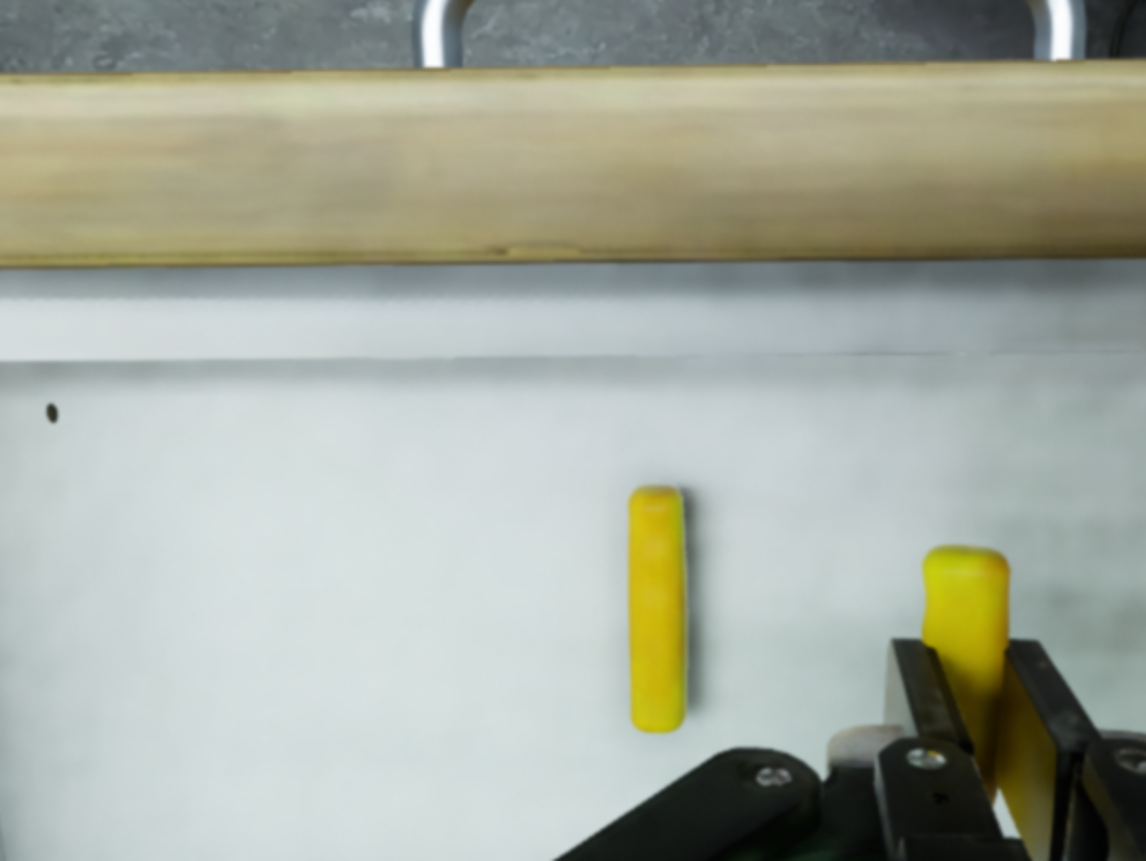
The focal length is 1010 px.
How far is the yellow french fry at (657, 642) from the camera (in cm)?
22.5
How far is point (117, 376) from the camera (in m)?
0.225
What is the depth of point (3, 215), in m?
0.098
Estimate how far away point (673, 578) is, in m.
0.218
